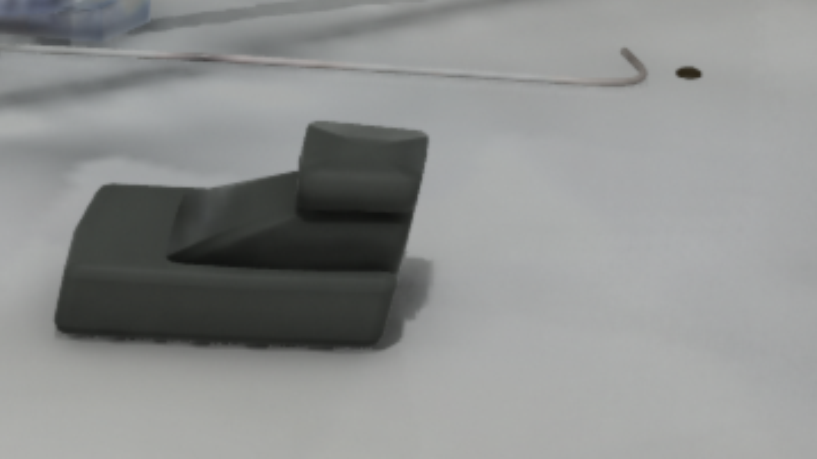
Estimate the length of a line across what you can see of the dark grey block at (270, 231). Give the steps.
True size ≈ 10.9 cm
Edge pixels: (78, 224), (408, 236)
Apparent size = sqrt((408 - 78)^2 + (236 - 224)^2) = 330 px
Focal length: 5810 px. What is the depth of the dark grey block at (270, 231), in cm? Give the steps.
Depth = focal length * true size / apparent size = 5810 * 10.9 / 330 = 191.9 cm
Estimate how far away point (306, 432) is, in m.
1.830
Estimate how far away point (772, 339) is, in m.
1.884
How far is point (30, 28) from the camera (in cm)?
208.0
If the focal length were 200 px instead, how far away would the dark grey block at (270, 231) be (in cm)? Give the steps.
Depth = focal length * true size / apparent size = 200 * 10.9 / 330 = 6.6 cm
